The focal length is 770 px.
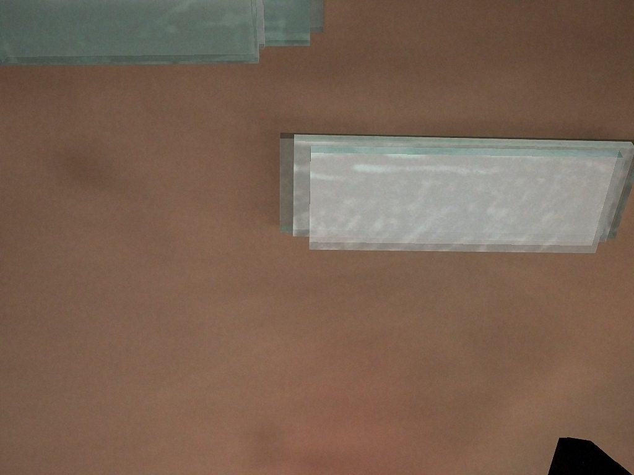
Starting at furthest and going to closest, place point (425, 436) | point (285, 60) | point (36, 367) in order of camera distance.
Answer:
1. point (425, 436)
2. point (36, 367)
3. point (285, 60)

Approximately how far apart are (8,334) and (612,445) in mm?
192

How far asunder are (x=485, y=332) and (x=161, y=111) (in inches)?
4.34

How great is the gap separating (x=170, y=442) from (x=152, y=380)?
0.098 ft

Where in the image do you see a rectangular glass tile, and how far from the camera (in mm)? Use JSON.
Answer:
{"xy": [563, 210], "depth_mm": 182}

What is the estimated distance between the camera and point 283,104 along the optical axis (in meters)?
0.175

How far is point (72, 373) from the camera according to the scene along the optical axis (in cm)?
22.8

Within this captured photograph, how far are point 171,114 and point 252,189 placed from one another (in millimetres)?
27

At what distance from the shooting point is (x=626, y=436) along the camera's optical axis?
0.248 m

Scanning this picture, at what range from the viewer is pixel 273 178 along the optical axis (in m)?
0.187

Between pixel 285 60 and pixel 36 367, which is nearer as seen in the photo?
pixel 285 60

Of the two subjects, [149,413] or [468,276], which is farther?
[149,413]

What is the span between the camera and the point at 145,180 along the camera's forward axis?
0.614 feet

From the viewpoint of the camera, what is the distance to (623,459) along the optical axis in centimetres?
25.6

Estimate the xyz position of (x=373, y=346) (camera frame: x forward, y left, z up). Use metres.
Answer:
(0.222, -0.016, -0.032)

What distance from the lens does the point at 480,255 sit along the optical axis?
7.96 inches

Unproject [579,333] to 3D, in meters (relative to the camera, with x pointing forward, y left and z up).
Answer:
(0.220, -0.076, -0.027)

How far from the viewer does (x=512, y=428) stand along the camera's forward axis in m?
0.245
